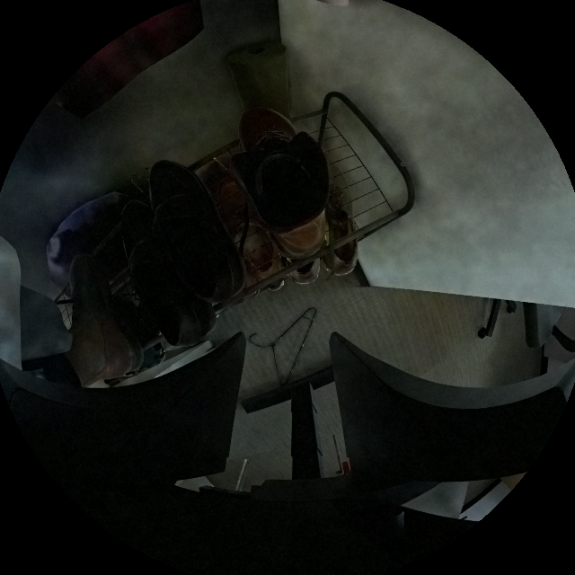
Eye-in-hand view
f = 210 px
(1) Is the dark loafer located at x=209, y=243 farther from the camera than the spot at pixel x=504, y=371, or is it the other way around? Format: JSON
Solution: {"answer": "spot at pixel x=504, y=371"}
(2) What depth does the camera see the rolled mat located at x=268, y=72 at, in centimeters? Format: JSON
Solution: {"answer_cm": 28.7}
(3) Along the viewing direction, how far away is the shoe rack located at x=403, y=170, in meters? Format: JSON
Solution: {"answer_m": 0.254}
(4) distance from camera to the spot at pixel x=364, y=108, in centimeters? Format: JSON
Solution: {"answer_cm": 25.6}
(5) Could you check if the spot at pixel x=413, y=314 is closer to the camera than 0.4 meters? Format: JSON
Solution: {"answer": false}
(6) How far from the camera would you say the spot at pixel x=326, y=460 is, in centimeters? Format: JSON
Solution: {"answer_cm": 89.9}
